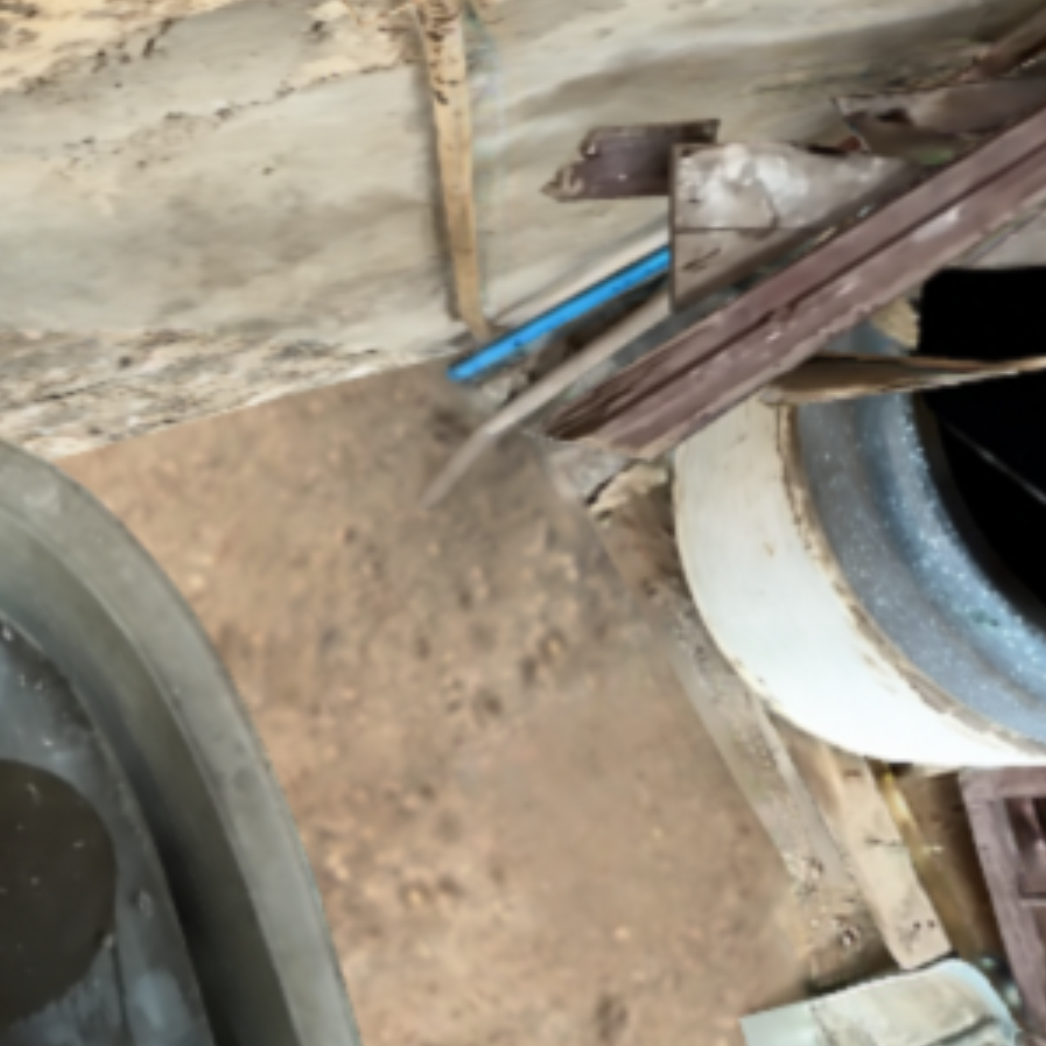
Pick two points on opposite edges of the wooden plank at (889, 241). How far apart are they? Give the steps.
True span ≈ 5.8 cm
Endpoints: (870, 210), (916, 283)
Span in the image = √((916 − 870)² + (283 − 210)²) = 86 px
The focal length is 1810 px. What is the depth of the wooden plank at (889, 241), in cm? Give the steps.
Depth = focal length × true span ÷ span in the image = 1810 × 5.8 ÷ 86 = 122.1 cm
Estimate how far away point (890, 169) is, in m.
1.230
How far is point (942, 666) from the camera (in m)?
1.418
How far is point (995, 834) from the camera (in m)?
2.026
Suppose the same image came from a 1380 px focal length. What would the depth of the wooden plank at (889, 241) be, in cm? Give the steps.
Depth = focal length × true span ÷ span in the image = 1380 × 5.8 ÷ 86 = 93.1 cm
